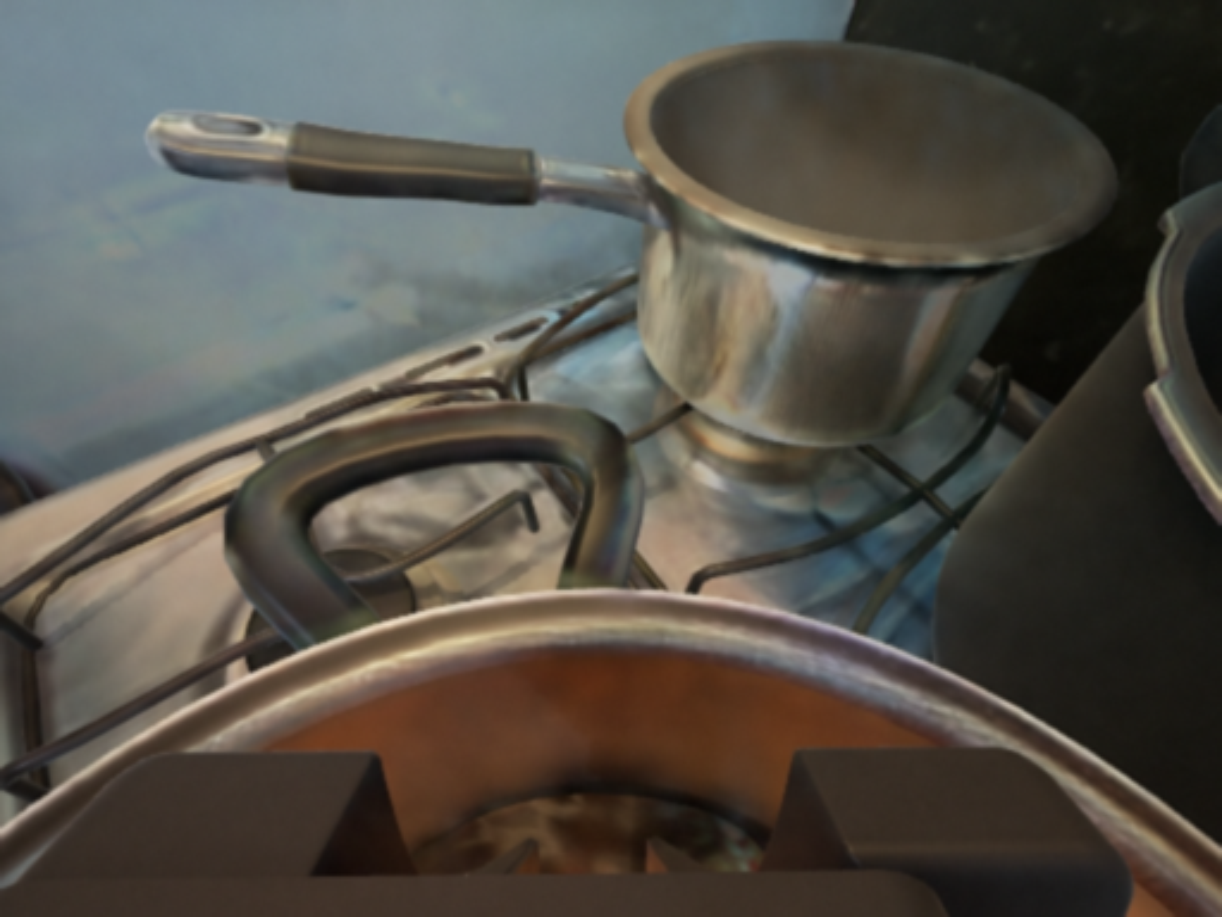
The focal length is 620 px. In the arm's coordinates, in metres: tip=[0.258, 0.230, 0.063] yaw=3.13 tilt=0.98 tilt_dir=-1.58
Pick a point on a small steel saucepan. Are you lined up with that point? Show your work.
Small steel saucepan: at (824, 311)
Spot straight below the gripper: (593, 869)
Offset right in the image ≈ 0.079 m
Offset up in the image ≈ 0.153 m
Image right, in the arm's axes = (cos(yaw), sin(yaw)) = (cos(3.13), sin(3.13)) = (-1.000, 0.012)
Image up, in the arm's axes = (-sin(yaw), cos(yaw)) = (-0.012, -1.000)
Move = offset right × image right + offset up × image up = 0.079 × (-1.000, 0.012) + 0.153 × (-0.012, -1.000) = (-0.081, -0.152) m
Target = tip + move = (0.258, 0.230) + (-0.081, -0.152) = (0.177, 0.078) m
Distance to move = √((-0.081)² + (-0.152)²) = 0.172 m
Lined up (within 0.02 m)? 0.172 ≥ 0.02, so no
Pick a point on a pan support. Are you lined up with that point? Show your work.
Pan support: at (34, 741)
Spot straight below the gripper: (593, 869)
Offset right in the image ≈ -0.206 m
Offset up in the image ≈ 0.045 m
Image right, in the arm's axes = (cos(yaw), sin(yaw)) = (cos(3.13), sin(3.13)) = (-1.000, 0.012)
Image up, in the arm's axes = (-sin(yaw), cos(yaw)) = (-0.012, -1.000)
Move = offset right × image right + offset up × image up = -0.206 × (-1.000, 0.012) + 0.045 × (-0.012, -1.000) = (0.205, -0.047) m
Target = tip + move = (0.258, 0.230) + (0.205, -0.047) = (0.463, 0.183) m
Distance to move = √(0.205² + (-0.047)²) = 0.210 m
Lined up (within 0.02 m)? 0.210 ≥ 0.02, so no
